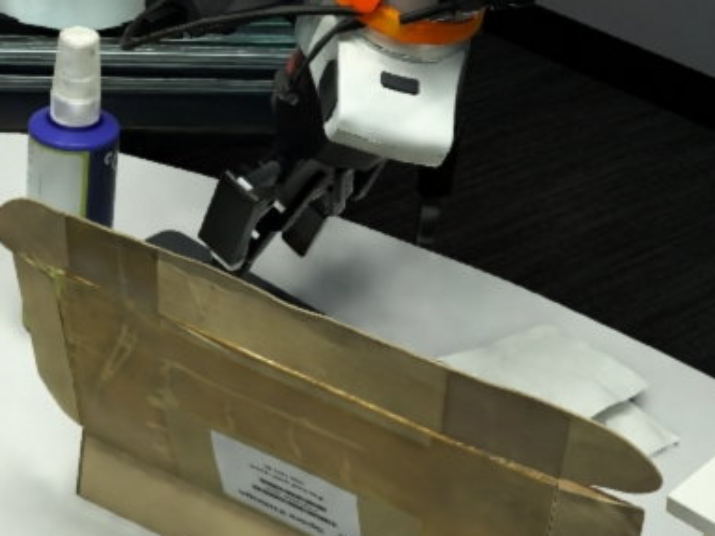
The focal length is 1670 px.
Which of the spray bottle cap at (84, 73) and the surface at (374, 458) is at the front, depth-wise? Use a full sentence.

Measured from the camera, the closer of the spray bottle cap at (84, 73) and the surface at (374, 458) is the surface at (374, 458).

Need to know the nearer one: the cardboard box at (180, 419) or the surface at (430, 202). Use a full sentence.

Measured from the camera, the closer of the cardboard box at (180, 419) and the surface at (430, 202) is the cardboard box at (180, 419).

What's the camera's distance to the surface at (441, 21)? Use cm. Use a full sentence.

From where the picture was taken, the surface at (441, 21) is about 84.8cm away.

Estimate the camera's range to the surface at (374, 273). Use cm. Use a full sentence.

From the lens, the surface at (374, 273) is about 109.9cm away.

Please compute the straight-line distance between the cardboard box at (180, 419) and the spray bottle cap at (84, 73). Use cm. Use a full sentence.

The vector from the cardboard box at (180, 419) to the spray bottle cap at (84, 73) has a length of 22.3cm.

